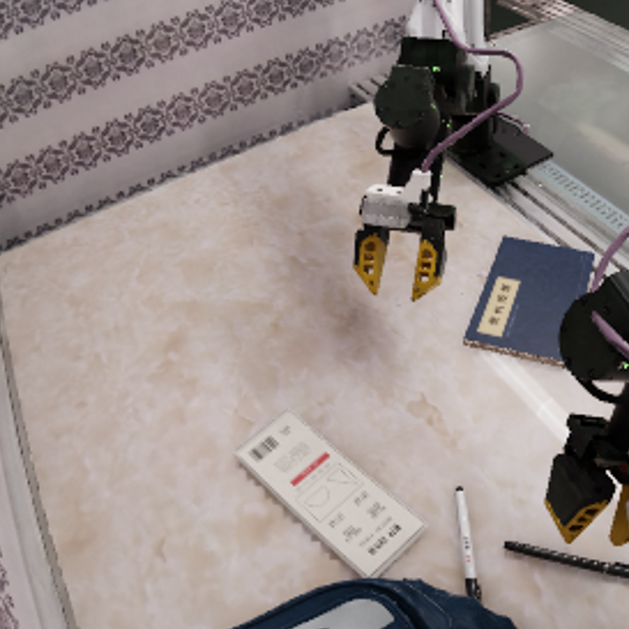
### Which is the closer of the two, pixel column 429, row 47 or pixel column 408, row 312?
Pixel column 429, row 47 sits closer.

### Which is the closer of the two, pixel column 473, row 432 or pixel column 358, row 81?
Pixel column 473, row 432 sits closer.

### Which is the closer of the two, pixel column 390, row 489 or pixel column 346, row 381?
Pixel column 390, row 489 sits closer.

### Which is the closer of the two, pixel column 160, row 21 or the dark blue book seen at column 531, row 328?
The dark blue book seen at column 531, row 328 sits closer.

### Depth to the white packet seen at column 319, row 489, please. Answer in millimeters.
I'd estimate 655 millimeters.

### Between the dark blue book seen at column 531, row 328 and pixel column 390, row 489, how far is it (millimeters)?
Approximately 249 millimeters.

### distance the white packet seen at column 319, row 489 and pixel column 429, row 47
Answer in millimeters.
Roughly 476 millimeters.

